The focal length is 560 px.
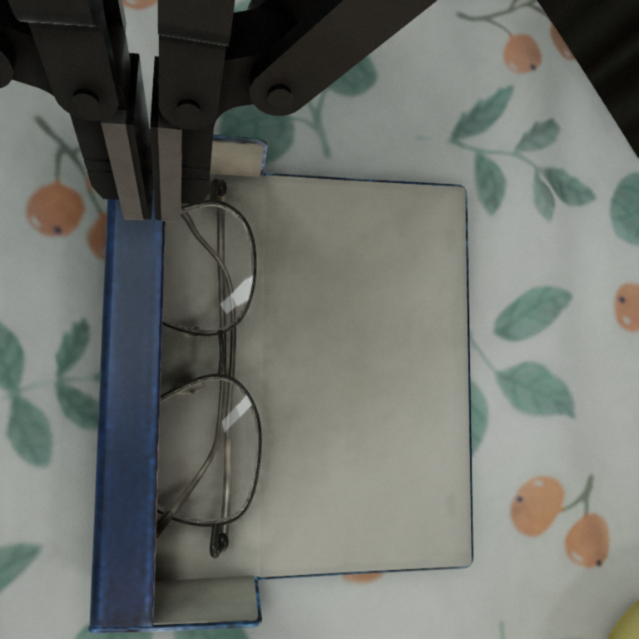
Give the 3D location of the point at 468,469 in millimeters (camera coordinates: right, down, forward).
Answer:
(62, 62, 230)

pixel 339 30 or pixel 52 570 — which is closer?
pixel 339 30

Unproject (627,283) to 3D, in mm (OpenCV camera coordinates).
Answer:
(140, -16, 252)

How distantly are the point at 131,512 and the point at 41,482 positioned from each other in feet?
0.169

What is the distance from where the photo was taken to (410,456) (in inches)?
8.90

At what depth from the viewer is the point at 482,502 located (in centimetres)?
23.1

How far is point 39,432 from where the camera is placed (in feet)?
0.671

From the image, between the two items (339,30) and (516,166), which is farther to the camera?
(516,166)

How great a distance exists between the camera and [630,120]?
0.468 m

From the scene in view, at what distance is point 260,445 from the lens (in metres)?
0.196

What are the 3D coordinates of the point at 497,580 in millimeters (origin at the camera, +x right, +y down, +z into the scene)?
(74, 107, 229)

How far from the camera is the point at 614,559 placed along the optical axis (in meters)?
0.239

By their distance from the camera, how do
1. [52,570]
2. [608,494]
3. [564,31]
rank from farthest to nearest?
[564,31], [608,494], [52,570]

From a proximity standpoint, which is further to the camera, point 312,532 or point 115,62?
point 312,532

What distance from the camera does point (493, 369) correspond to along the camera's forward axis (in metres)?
0.236

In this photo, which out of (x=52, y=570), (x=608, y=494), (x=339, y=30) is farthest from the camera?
(x=608, y=494)

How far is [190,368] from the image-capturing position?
0.214m

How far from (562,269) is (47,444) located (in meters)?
0.223

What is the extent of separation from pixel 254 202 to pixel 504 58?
13.2cm

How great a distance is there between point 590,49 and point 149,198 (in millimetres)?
421

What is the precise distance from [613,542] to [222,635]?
6.60 inches

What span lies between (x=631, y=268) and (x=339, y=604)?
0.636ft

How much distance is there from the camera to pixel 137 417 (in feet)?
0.582
